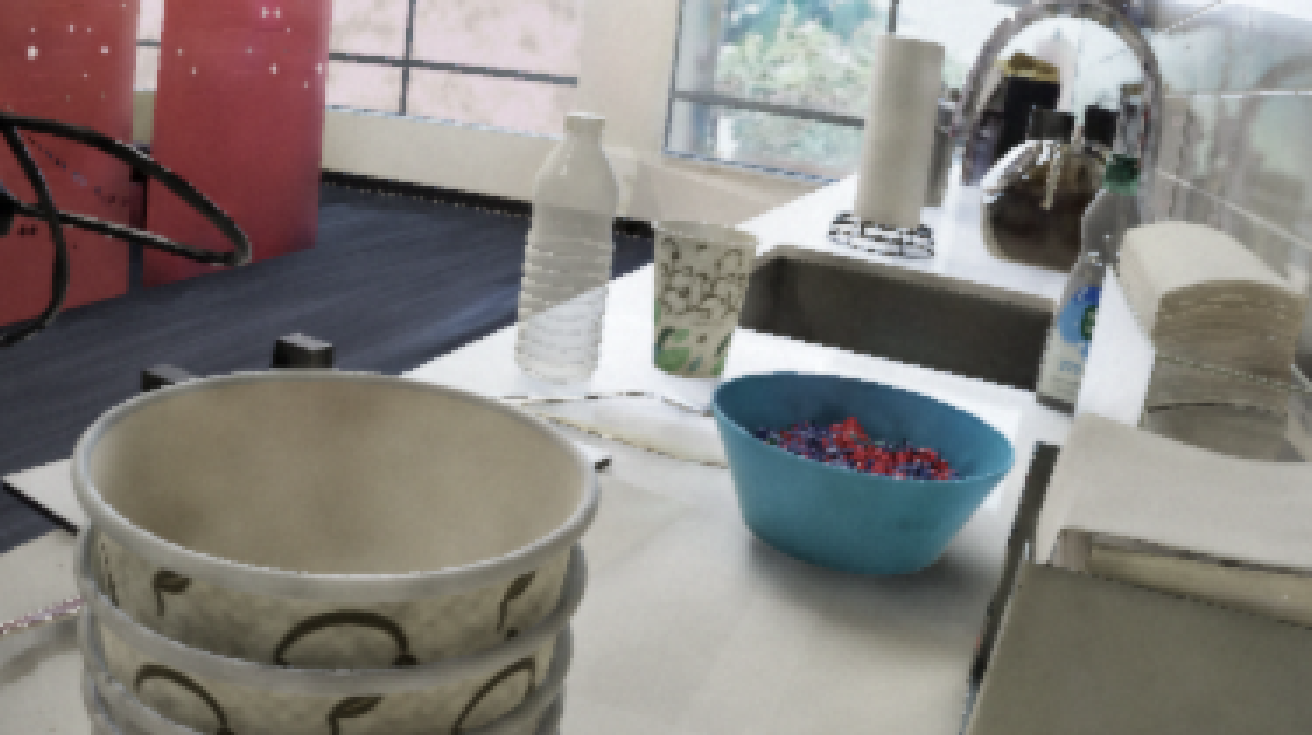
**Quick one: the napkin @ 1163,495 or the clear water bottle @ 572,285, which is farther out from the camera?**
The clear water bottle

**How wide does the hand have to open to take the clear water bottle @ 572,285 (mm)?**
63 millimeters

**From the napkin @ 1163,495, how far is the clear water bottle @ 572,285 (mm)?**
494 millimeters

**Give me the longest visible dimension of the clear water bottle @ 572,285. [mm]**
184 millimeters

